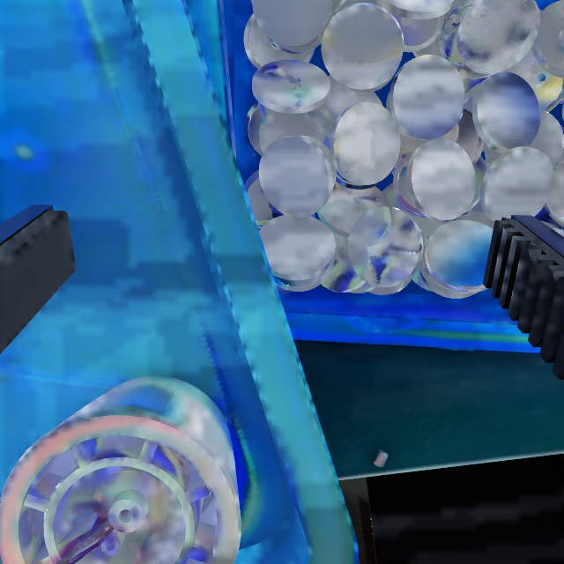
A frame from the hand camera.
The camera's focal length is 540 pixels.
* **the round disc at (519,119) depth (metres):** 0.219
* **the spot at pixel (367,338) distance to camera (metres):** 0.237
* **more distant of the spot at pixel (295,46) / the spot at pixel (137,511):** spot at pixel (295,46)
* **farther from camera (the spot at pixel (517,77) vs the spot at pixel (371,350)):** spot at pixel (371,350)
